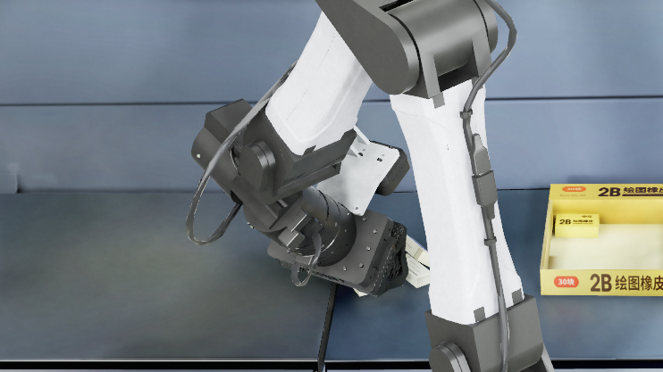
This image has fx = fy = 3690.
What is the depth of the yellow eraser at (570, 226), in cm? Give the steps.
Actual size ≈ 3.9 cm
Edge pixels: (555, 226), (598, 226)
Size in pixels = 598 - 555 = 43 px
Depth = focal length × actual size / size in pixels = 3690 × 3.9 / 43 = 334.7 cm
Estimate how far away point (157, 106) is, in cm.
341.3
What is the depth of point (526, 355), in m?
2.957
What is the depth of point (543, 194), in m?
3.424
